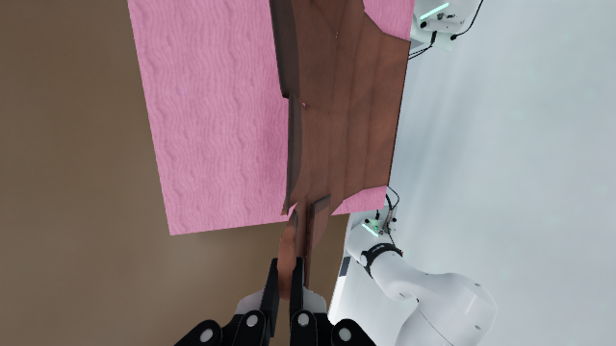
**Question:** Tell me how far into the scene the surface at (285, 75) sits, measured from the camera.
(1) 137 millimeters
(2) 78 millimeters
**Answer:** 1

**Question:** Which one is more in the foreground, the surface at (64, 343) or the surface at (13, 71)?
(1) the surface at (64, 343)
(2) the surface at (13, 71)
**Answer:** 2

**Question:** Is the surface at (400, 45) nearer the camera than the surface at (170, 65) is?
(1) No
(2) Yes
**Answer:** 1

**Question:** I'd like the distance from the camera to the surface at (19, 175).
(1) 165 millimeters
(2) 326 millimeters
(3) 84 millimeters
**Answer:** 2

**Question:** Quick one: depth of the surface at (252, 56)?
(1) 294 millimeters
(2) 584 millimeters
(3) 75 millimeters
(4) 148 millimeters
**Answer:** 1

